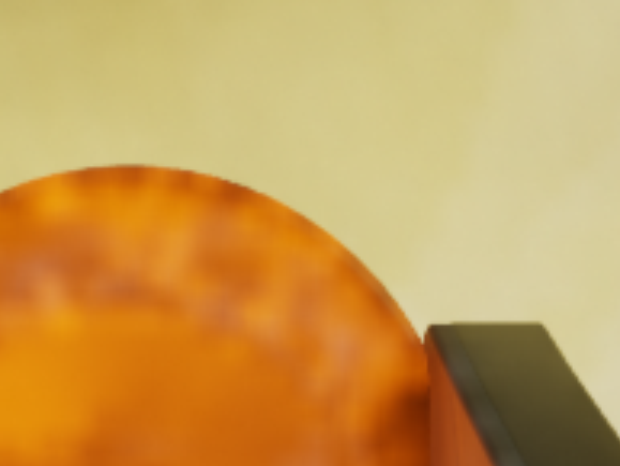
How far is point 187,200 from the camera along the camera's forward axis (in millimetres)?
110

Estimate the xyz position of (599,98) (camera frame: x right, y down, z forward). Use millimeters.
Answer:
(32, -15, 223)

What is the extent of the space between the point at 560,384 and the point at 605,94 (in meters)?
0.124

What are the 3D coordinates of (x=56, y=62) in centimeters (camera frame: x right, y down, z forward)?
(-2.9, -1.9, 21.8)

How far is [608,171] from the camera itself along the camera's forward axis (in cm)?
22.5

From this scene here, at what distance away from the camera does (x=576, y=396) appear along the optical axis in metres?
0.101

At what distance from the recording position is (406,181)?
8.81 inches

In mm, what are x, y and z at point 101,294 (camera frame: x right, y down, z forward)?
(-12, 3, 108)

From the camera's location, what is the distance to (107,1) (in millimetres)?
217

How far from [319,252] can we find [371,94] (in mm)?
112

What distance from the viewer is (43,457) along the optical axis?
11.0cm

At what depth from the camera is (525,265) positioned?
0.227 metres

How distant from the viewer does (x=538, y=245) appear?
0.227 metres

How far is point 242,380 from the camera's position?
109 mm
